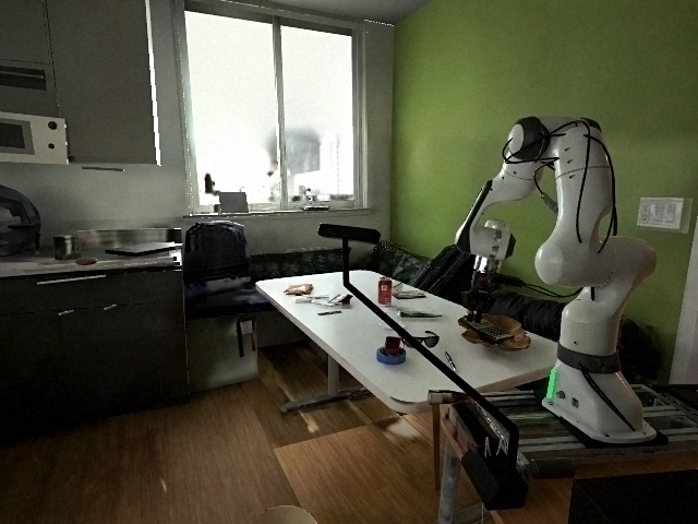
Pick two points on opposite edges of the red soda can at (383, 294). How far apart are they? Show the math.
Physical size ≈ 12.8 cm
Endpoints: (383, 304), (385, 277)
Apparent size = √((385 - 383)² + (304 - 277)²) = 27 px
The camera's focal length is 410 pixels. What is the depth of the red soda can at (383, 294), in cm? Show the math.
Distance from the camera = focal length · physical size / apparent size = 410 · 12.8 / 27 = 194.4 cm
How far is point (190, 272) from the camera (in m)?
2.63
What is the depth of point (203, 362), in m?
2.55
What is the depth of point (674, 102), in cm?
156.8
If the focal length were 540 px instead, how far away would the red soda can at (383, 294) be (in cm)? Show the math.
Distance from the camera = focal length · physical size / apparent size = 540 · 12.8 / 27 = 256.0 cm
